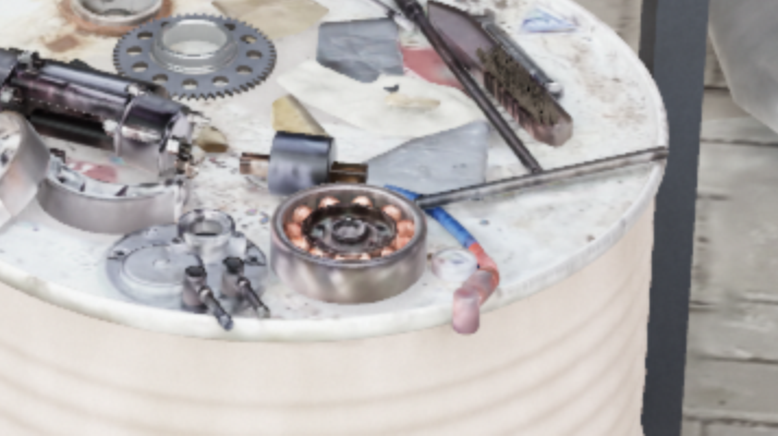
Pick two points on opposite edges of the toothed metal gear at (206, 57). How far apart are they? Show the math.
Physical span ~ 11.9 cm
Endpoints: (113, 57), (276, 57)
Span in pixels = 276 - 113 = 163 px
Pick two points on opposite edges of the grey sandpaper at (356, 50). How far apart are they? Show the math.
Physical span ~ 6.3 cm
Endpoints: (316, 54), (400, 47)
Span in pixels = sqrt((400 - 316)**2 + (54 - 47)**2) = 84 px
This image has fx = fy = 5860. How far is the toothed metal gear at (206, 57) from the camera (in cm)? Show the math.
Distance = focal length * physical span / span in pixels = 5860 * 11.9 / 163 = 427.8 cm
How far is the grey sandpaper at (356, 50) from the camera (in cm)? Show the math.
Distance = focal length * physical span / span in pixels = 5860 * 6.3 / 84 = 439.5 cm
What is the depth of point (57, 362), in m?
4.024
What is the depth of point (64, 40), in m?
4.309
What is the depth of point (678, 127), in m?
4.587
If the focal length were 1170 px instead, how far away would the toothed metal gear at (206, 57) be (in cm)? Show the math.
Distance = focal length * physical span / span in pixels = 1170 * 11.9 / 163 = 85.4 cm
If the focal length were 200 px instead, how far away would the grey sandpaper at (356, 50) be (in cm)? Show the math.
Distance = focal length * physical span / span in pixels = 200 * 6.3 / 84 = 15.0 cm
